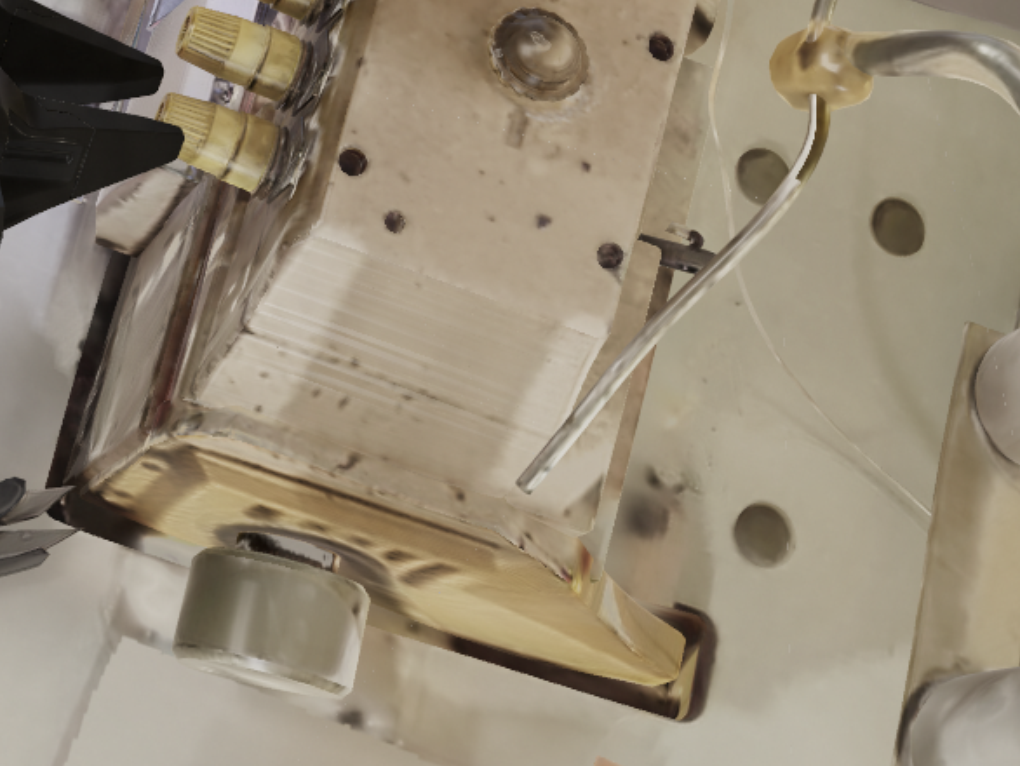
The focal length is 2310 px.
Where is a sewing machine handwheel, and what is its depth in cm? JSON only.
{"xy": [298, 627], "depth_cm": 77.6}
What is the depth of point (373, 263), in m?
0.695
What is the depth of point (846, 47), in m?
0.544
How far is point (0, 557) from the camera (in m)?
0.832
